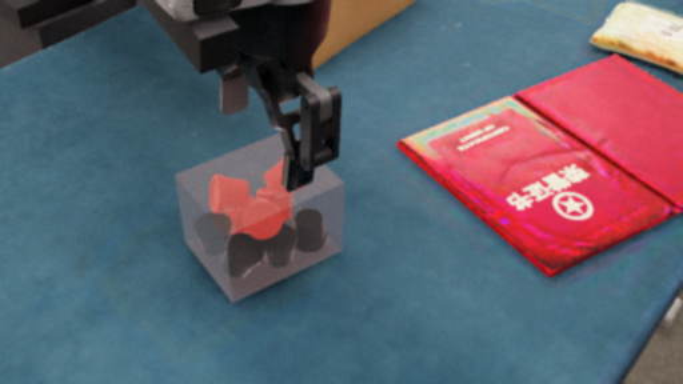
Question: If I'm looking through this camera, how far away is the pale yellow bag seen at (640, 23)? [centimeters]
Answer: Approx. 96.6 cm

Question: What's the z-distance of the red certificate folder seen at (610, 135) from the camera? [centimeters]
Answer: Approx. 84.2 cm

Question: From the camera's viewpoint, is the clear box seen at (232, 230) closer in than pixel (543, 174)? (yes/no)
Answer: Yes

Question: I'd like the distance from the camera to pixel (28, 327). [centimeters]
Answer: Approx. 64.4 cm

